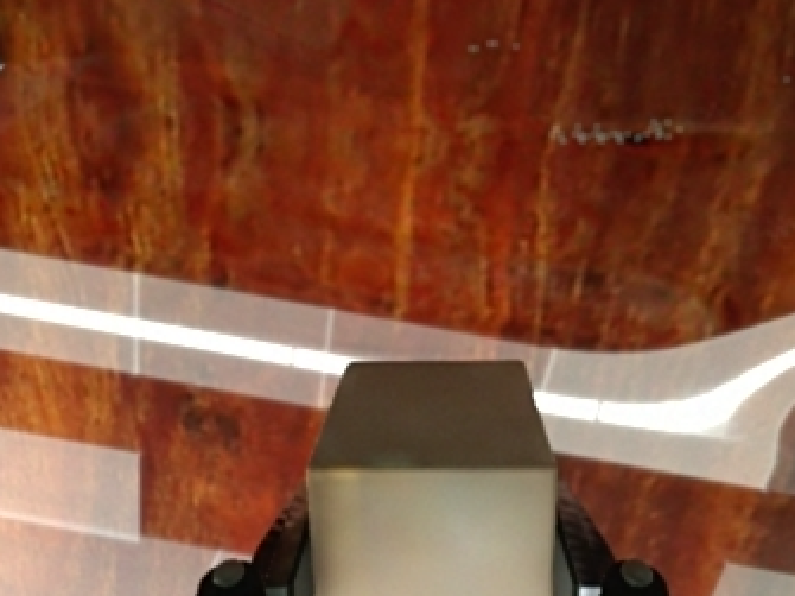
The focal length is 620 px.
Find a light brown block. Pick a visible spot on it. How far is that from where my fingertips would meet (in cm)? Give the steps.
Where the fingertips would meet: at (433, 503), depth: about 16.9 cm
Light brown block: at (468, 518), depth: about 14.0 cm
Ahead = object depth - fingertip depth = 14.0 - 16.9 = -2.9 cm
Right of the fingertips: about 0.8 cm
Down from the fingertips: about -0.9 cm
Total distance = sqrt(ahead^2 + right^2 + down^2) = sqrt((-2.9)^2 + 0.8^2 + (-0.9)^2) = 3.1 cm
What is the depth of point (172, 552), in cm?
37.3
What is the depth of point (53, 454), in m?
0.355
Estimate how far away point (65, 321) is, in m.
0.324
